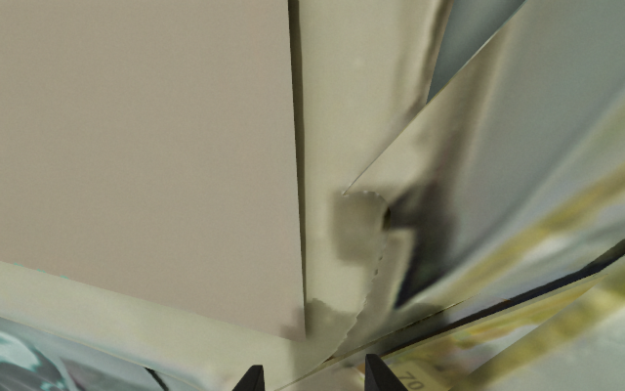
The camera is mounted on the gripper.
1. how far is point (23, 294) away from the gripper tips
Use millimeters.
about 322 millimeters
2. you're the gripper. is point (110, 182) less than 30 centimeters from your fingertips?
yes
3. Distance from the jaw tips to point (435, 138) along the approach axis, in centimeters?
about 5.0 centimeters
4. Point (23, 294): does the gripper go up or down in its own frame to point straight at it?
down
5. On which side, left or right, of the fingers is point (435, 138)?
right
